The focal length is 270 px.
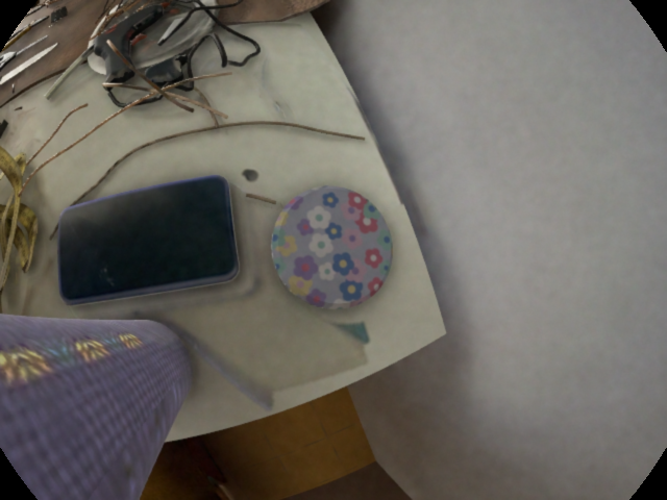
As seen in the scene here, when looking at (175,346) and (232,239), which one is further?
(232,239)

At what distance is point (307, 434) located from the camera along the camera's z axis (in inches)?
30.60

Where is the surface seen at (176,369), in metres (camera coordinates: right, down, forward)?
(-0.088, 0.067, 0.122)

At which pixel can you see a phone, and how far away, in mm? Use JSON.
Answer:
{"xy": [131, 249], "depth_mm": 155}

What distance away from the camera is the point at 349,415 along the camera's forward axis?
83.1 centimetres

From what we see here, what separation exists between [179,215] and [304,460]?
0.979 metres

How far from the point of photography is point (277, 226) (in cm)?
18.4

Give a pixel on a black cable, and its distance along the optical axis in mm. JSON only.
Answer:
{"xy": [165, 70], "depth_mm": 173}

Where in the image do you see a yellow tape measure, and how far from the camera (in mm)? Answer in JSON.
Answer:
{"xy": [32, 219], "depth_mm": 128}

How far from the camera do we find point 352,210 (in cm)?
20.0

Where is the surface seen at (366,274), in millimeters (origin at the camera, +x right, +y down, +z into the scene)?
(24, 18, 193)

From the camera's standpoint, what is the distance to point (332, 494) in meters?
0.676

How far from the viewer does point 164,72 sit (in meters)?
0.173

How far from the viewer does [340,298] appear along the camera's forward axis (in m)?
0.185

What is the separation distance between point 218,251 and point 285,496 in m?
1.074

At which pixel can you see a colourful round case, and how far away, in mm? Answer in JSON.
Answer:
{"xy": [323, 248], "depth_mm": 188}

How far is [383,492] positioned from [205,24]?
3.922 ft

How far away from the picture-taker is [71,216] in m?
0.141

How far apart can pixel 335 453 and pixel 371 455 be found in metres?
0.154

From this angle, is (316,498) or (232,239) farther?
(316,498)
